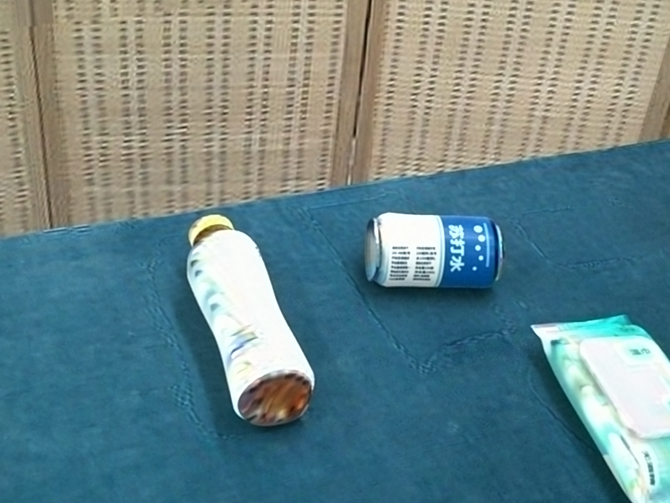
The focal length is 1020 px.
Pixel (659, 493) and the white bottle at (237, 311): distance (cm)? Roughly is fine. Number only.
35
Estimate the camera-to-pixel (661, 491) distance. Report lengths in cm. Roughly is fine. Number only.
76
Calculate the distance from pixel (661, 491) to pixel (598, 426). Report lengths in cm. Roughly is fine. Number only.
7
